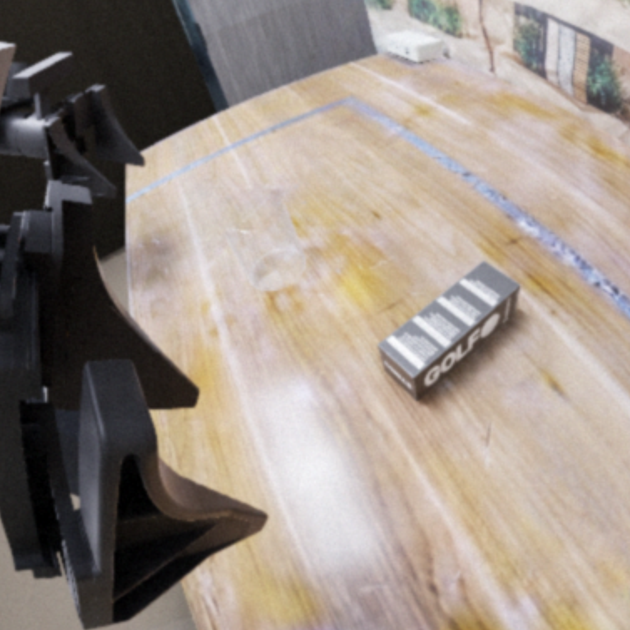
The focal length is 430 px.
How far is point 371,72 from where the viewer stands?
82.1 centimetres

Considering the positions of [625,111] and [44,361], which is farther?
[625,111]

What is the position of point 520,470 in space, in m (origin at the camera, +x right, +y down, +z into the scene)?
(0.154, 0.118, 0.281)

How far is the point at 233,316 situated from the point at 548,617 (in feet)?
1.337

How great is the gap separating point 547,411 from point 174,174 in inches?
27.80

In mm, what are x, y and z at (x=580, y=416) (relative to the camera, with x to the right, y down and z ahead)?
(212, 82, 289)

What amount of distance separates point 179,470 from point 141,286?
0.917ft

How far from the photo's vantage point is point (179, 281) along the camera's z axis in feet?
1.726

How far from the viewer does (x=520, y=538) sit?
24.9 cm

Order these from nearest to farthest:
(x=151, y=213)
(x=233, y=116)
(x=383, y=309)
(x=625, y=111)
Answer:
(x=383, y=309)
(x=625, y=111)
(x=151, y=213)
(x=233, y=116)

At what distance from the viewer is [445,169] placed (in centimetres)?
53.0

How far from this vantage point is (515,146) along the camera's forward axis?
0.531 m

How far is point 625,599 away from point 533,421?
0.162 meters

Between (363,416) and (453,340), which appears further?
(363,416)

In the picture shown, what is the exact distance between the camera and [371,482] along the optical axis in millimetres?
310

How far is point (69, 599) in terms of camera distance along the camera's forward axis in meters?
1.104

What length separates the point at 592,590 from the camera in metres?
0.207
